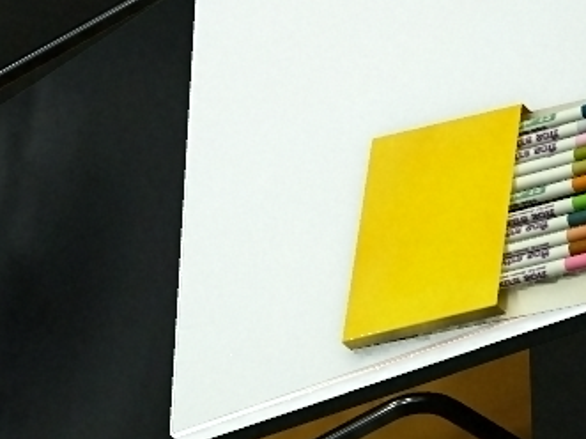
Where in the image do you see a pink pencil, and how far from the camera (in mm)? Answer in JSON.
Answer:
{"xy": [521, 273], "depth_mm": 1635}

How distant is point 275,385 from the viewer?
171.3cm

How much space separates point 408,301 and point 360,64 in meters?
0.18

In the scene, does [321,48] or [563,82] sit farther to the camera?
[321,48]

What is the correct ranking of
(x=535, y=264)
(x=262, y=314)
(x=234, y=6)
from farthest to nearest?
(x=234, y=6) → (x=262, y=314) → (x=535, y=264)

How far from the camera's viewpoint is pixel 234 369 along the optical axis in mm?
1737

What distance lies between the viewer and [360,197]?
68.63 inches

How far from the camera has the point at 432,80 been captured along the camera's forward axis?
5.753ft

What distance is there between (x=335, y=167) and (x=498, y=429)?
1.288 ft

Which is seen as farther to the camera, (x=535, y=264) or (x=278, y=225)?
(x=278, y=225)

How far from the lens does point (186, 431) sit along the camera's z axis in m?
1.74

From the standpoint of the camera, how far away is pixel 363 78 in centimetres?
178.6

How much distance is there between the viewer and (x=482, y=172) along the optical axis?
1.68m

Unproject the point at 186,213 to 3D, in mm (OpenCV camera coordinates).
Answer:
(-58, -3, 1819)

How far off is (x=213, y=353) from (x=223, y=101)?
16.5 cm

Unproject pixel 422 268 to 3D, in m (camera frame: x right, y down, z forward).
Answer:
(0.065, 0.025, 1.675)

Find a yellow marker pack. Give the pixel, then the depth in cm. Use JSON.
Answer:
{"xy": [436, 188], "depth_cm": 169.7}

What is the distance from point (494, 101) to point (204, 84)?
8.37 inches

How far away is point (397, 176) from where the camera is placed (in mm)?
1719
